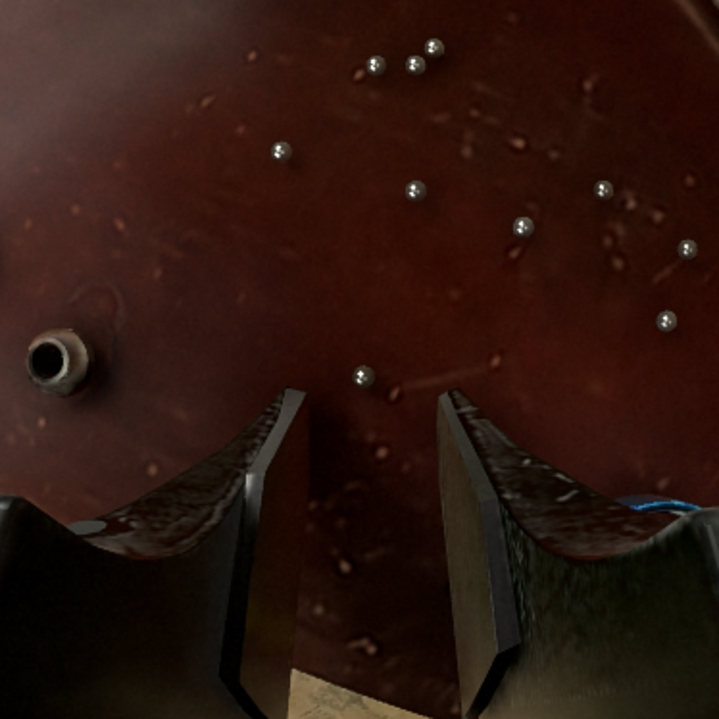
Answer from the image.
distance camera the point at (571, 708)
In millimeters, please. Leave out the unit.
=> 57
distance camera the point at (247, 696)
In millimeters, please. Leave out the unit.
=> 84
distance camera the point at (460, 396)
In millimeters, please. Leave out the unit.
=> 135
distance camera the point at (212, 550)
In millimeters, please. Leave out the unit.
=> 76
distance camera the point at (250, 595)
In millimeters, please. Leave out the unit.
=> 84
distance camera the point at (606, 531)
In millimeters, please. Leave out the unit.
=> 69
